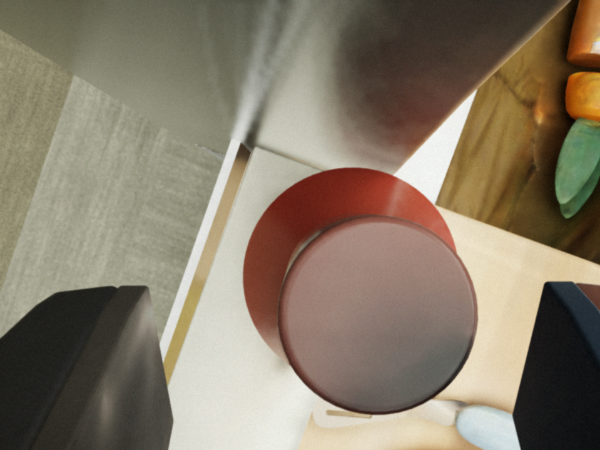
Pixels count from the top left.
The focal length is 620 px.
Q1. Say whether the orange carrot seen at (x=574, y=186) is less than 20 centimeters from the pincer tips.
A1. nope

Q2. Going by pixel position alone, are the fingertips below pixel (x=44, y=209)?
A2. yep

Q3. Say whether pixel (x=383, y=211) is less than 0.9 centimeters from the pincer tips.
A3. nope

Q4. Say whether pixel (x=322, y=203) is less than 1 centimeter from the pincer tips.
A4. nope

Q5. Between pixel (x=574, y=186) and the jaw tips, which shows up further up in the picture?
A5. pixel (x=574, y=186)

